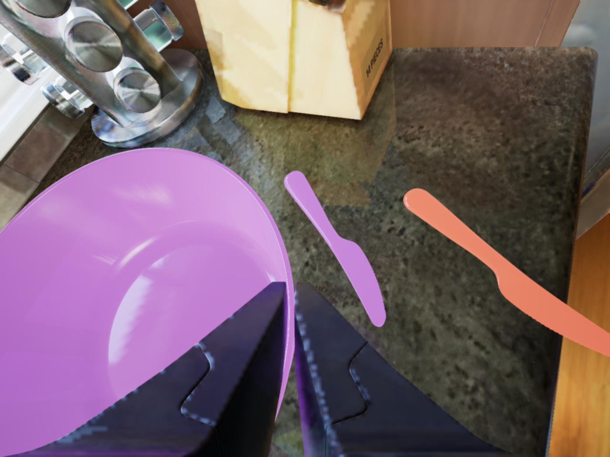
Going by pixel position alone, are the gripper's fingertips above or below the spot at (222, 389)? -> above
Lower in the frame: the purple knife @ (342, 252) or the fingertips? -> the fingertips
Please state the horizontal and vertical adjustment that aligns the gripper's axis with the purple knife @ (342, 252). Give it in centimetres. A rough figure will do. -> right: 4cm, down: 6cm
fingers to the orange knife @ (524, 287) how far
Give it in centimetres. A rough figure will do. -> 21cm
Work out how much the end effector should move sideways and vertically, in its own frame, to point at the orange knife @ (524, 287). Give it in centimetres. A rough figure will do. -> right: 16cm, down: 6cm
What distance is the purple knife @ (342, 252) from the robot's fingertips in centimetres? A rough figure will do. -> 19cm
